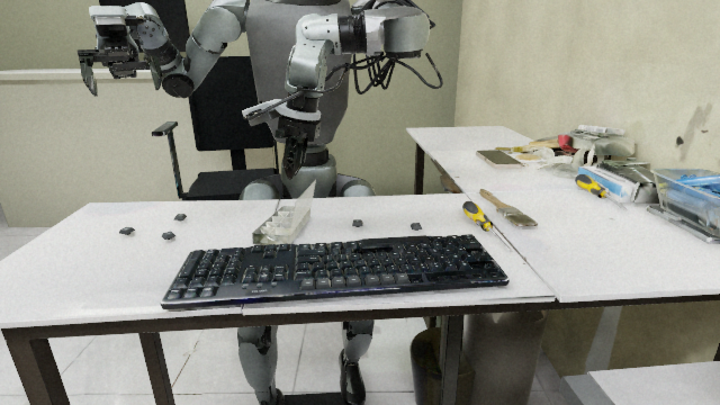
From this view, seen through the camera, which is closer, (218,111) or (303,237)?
(303,237)

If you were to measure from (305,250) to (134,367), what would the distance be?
3.766 feet

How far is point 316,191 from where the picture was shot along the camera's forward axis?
0.96 m

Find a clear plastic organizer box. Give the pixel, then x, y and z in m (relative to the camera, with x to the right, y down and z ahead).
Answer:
(275, 228), at (-0.140, 0.044, 0.672)

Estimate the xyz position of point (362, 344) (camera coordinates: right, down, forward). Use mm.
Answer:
(7, 377, 1078)

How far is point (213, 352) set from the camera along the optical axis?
4.726ft

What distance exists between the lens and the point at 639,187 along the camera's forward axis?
31.21 inches

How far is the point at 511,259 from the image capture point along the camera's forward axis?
1.987 ft

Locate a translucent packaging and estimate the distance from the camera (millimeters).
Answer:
(619, 144), 924 millimeters

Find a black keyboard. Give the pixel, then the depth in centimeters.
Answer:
[432,259], 56.7 centimeters

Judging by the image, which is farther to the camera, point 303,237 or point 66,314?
point 303,237

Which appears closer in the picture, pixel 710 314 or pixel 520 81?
pixel 710 314

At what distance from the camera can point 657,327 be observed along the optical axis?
881 millimetres

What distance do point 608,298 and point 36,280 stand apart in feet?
2.53

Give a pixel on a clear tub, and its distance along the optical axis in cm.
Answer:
[696, 201], 64.9 cm

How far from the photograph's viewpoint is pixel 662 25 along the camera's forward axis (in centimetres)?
85.7

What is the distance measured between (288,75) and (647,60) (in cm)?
80.7

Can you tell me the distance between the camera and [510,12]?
1731mm

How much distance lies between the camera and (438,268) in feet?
1.79

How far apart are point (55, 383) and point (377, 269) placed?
1.589 feet

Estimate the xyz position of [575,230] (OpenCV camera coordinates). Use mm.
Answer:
(371, 47, 700)
